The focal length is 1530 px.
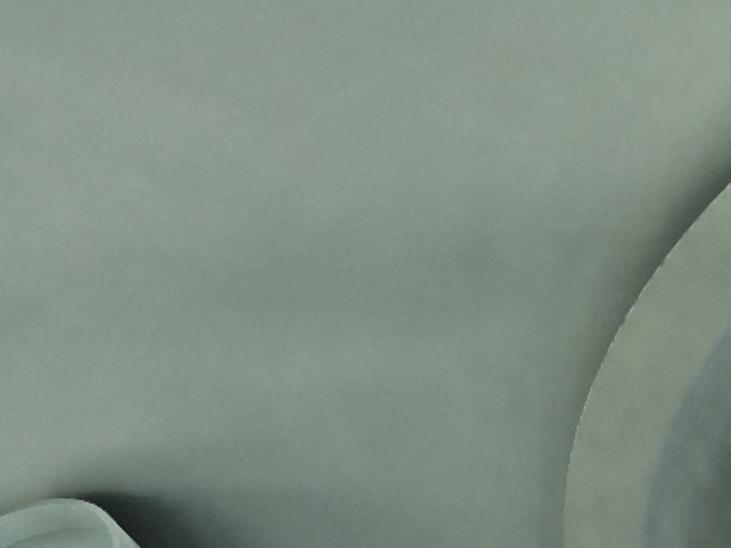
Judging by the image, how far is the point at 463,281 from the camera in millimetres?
231

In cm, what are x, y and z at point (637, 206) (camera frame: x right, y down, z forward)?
(3.9, -1.0, 21.9)

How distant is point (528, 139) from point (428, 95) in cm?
1.5

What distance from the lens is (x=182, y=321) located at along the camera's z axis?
242 millimetres

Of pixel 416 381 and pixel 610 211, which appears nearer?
pixel 610 211

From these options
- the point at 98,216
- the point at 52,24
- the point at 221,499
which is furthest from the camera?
the point at 221,499

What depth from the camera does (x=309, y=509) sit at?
0.884 feet

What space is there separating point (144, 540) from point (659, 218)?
0.12 metres

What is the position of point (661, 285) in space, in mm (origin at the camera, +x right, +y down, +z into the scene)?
(39, 1, 201)

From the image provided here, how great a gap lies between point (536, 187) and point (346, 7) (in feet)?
0.13

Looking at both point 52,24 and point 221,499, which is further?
point 221,499

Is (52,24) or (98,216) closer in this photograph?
(52,24)

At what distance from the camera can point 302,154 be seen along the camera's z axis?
8.61 inches

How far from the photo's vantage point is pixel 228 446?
261 millimetres

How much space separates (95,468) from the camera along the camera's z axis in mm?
268

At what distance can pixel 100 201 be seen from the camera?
0.23 m

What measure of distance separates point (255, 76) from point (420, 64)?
0.075ft

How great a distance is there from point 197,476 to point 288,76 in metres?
0.09

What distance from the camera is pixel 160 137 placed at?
0.719ft

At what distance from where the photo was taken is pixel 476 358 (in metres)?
0.24

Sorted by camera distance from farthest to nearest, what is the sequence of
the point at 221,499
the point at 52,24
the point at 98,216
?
the point at 221,499 → the point at 98,216 → the point at 52,24

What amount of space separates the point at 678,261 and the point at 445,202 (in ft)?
0.13

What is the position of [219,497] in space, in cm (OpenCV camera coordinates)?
(-2.5, 3.9, 26.9)
